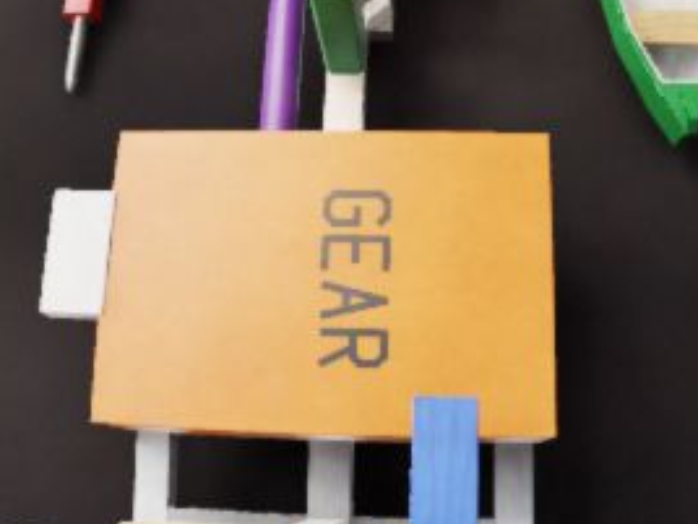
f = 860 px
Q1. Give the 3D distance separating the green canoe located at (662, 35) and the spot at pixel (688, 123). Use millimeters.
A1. 45

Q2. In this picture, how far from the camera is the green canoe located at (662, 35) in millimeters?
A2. 318

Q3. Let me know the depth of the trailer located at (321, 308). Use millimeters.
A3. 249

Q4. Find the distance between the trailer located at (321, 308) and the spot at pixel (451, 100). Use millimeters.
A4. 133

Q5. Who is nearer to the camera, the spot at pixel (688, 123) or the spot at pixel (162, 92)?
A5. spot at pixel (688, 123)

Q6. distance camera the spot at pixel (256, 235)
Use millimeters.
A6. 256

